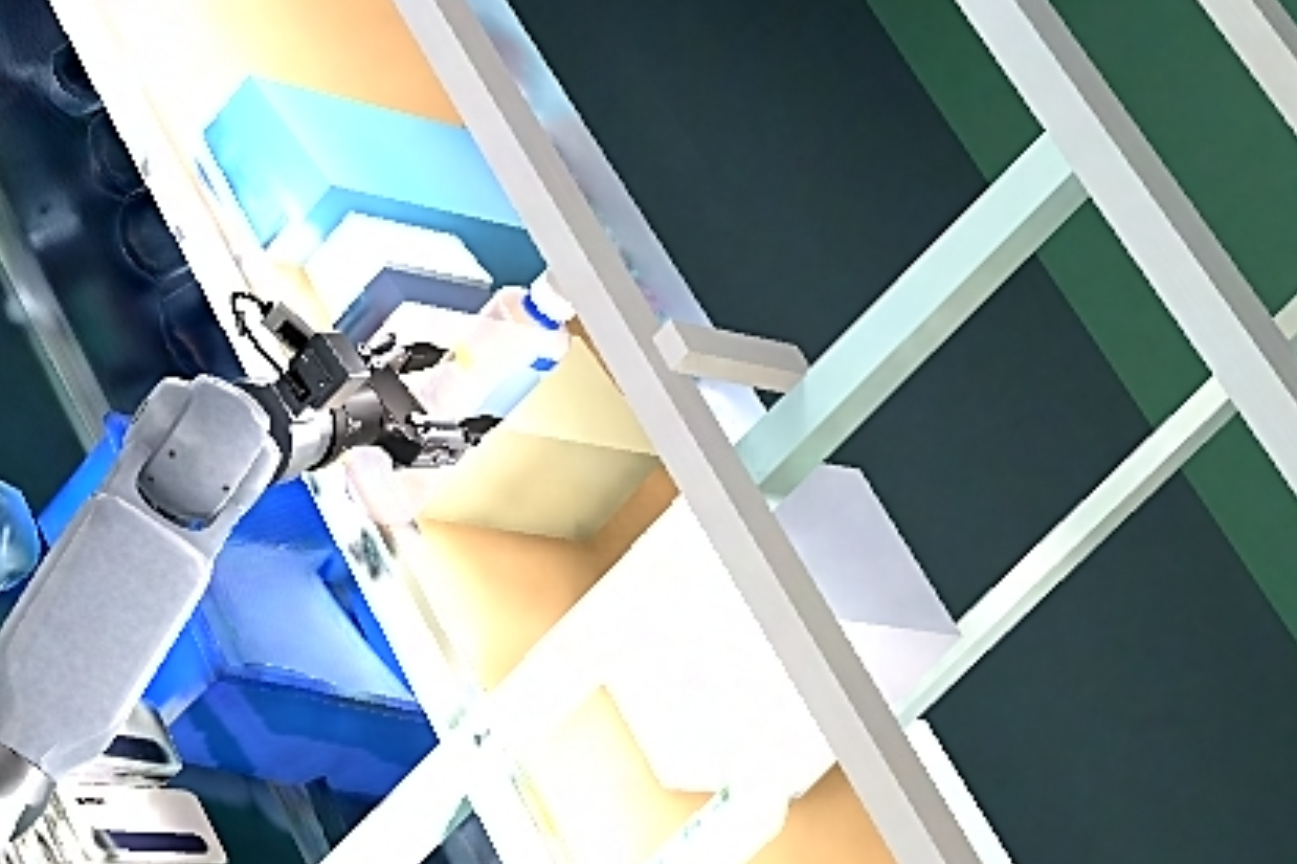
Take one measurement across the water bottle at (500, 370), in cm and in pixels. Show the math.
Physical span: about 6.7 cm
Opposite edges: (458, 333), (527, 395)
Apparent span = sqrt((527 - 458)^2 + (395 - 333)^2) = 93 px
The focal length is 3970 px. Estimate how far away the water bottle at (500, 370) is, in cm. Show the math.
Distance = focal length * physical span / apparent span = 3970 * 6.7 / 93 = 286.0 cm
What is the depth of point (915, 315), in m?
2.717
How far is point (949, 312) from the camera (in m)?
2.720
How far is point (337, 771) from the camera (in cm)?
370.1
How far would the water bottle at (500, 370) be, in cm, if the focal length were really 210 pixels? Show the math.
Distance = focal length * physical span / apparent span = 210 * 6.7 / 93 = 15.1 cm
